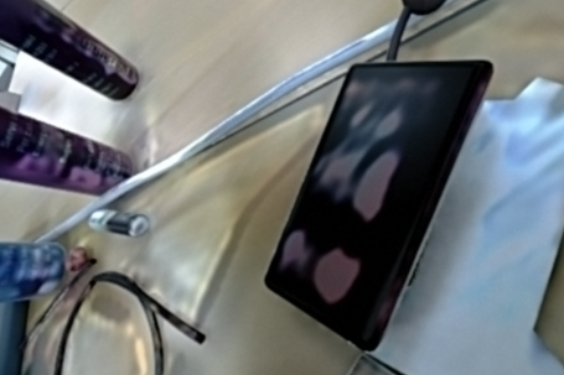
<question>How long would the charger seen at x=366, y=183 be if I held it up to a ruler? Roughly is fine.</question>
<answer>Estimated 13cm.</answer>
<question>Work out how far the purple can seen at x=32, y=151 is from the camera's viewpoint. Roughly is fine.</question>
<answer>17cm, roughly.</answer>
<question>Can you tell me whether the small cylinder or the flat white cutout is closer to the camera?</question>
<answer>Looks like the flat white cutout.</answer>
